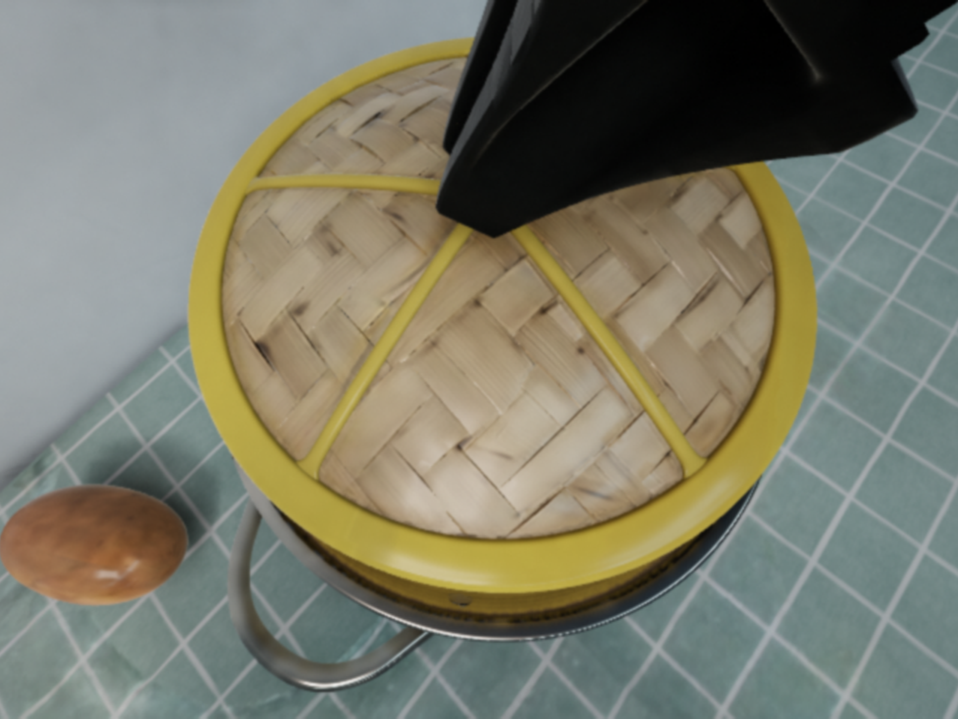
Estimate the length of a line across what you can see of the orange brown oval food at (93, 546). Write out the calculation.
Real span: about 6.3 cm
Edges: (93, 484), (93, 604)
Apparent span = 604 - 484 = 120 px
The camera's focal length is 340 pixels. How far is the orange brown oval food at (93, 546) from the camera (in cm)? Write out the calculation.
Depth = focal length * real span / apparent span = 340 * 6.3 / 120 = 17.9 cm
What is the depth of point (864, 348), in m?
0.23
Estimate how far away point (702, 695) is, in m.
0.18
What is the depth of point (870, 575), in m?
0.19
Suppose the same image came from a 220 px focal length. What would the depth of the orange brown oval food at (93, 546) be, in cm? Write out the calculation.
Depth = focal length * real span / apparent span = 220 * 6.3 / 120 = 11.6 cm
